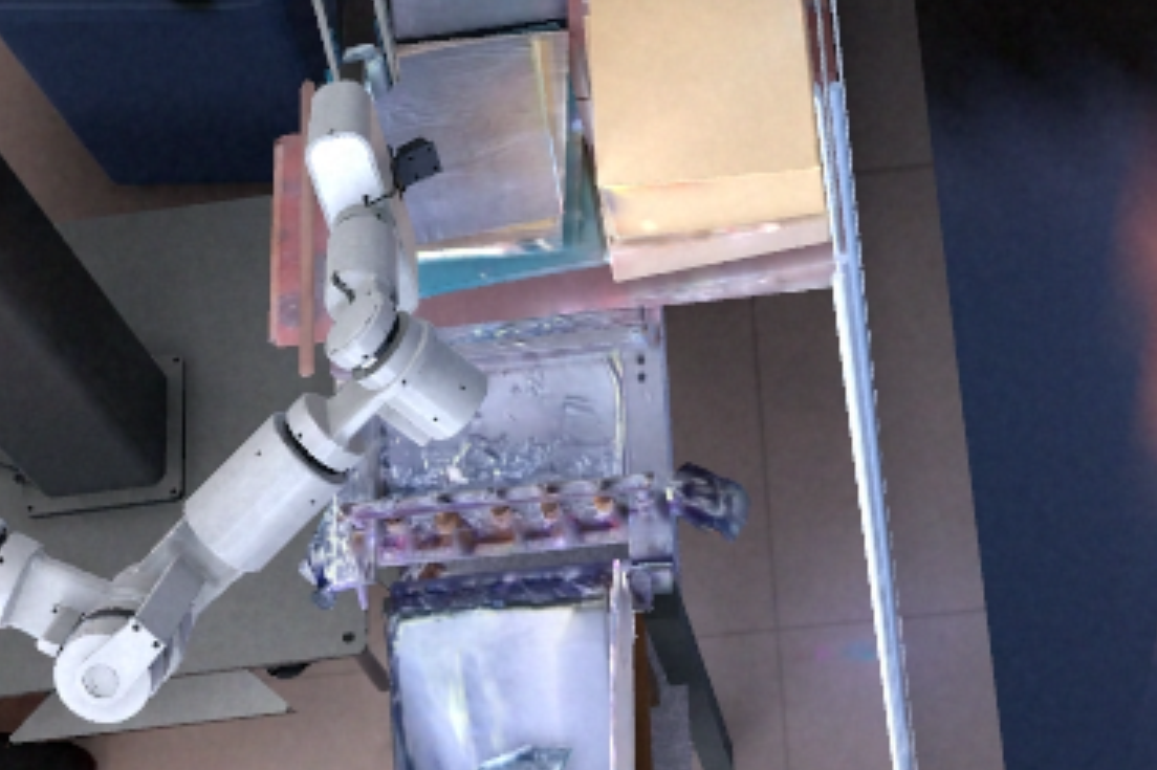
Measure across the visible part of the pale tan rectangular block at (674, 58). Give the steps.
Actual span ≈ 19.6 cm
Edges: (591, 66), (804, 47)
Apparent span = √((804 - 591)² + (66 - 47)²) = 214 px
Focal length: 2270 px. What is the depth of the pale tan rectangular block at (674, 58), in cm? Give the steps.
Depth = focal length × actual span / apparent span = 2270 × 19.6 / 214 = 207.9 cm
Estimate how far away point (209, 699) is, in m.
2.521
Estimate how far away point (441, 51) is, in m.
2.264
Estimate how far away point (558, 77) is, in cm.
223.4
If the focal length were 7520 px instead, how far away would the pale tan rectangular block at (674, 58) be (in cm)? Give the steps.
Depth = focal length × actual span / apparent span = 7520 × 19.6 / 214 = 688.7 cm
